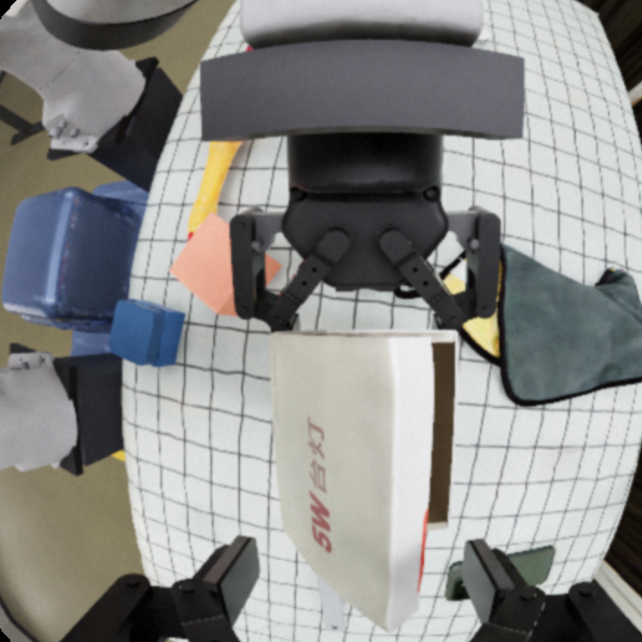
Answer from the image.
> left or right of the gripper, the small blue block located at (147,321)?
Left
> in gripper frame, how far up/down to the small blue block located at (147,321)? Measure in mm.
Up 115 mm
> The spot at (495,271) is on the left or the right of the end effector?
Right
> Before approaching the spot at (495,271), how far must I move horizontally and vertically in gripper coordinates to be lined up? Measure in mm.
Right 70 mm, up 129 mm
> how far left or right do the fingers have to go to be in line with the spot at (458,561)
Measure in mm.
Right 114 mm
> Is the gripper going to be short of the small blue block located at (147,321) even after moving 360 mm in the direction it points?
Nope
